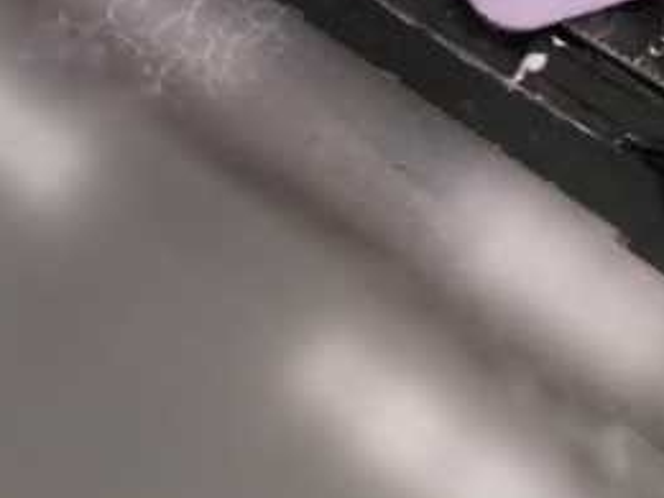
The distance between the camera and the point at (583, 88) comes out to 61.5 centimeters.
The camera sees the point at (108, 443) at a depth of 46.5 centimeters.
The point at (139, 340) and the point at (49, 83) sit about 19.1 centimeters from each other.
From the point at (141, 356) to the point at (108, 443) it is 5.2 centimeters.
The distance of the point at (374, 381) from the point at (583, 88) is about 27.1 centimeters.
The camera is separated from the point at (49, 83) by 55.8 centimeters.
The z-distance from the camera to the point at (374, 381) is 49.9 centimeters.
